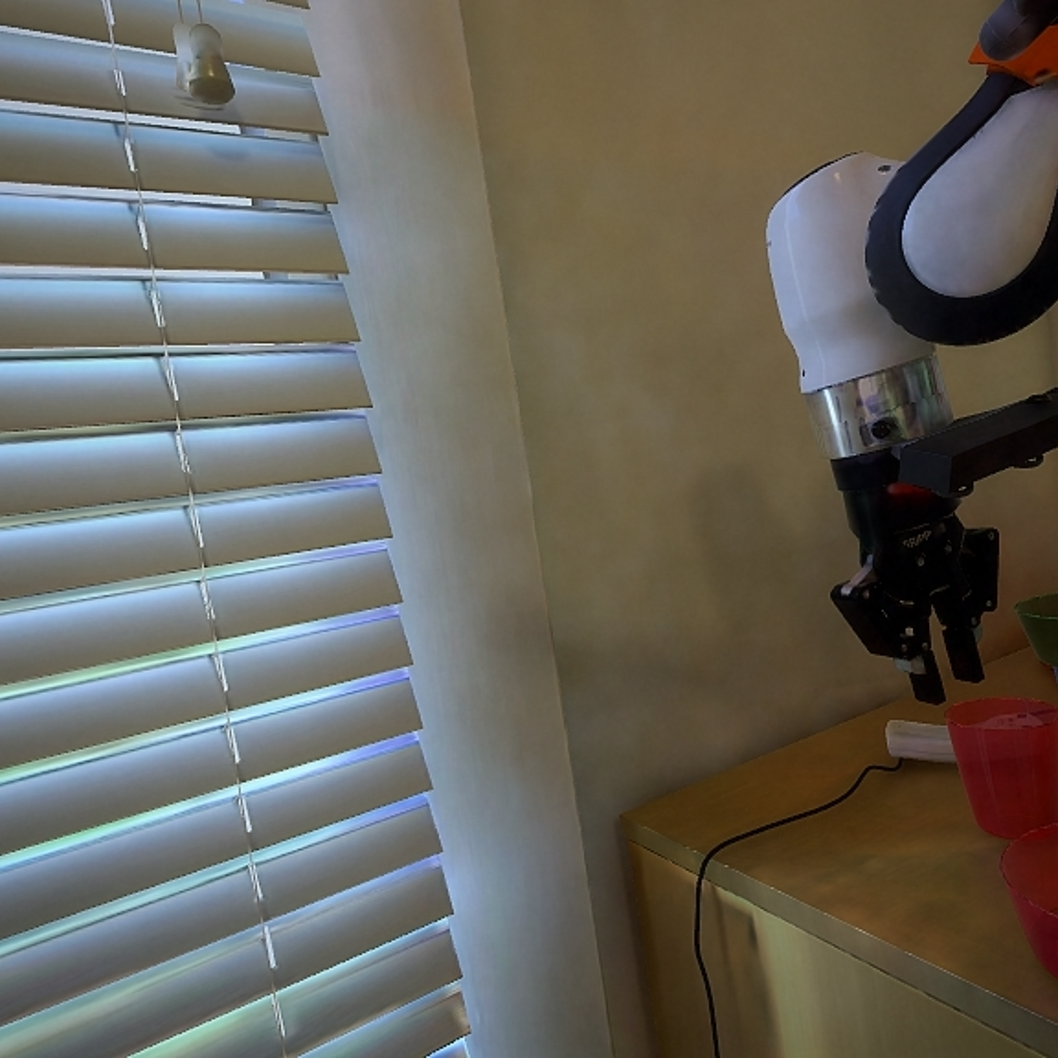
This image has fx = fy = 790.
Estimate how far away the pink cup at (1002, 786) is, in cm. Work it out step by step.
Physical size ≈ 10.4 cm
Edge pixels: (1002, 697), (1002, 837)
Size in pixels = 837 - 697 = 140 px
Depth = focal length × physical size / size in pixels = 790 × 10.4 / 140 = 58.7 cm
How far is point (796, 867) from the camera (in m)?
0.559
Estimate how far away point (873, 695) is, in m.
0.920
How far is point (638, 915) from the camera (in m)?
0.729
